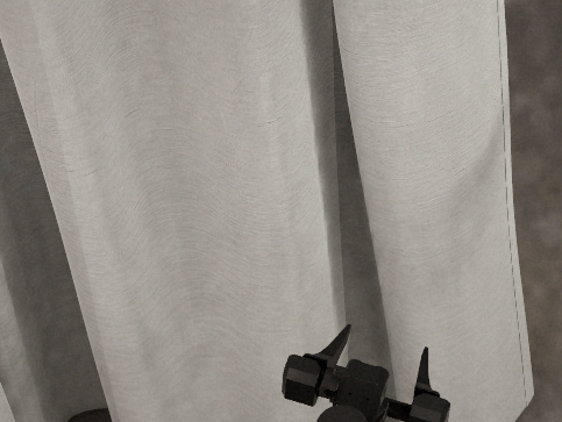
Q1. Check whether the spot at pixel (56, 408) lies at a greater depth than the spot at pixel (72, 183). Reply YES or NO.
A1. YES

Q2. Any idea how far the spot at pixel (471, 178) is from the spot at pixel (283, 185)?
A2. 0.27 meters

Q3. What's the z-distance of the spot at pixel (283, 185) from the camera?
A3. 3.82 meters

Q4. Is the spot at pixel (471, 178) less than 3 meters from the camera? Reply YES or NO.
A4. NO

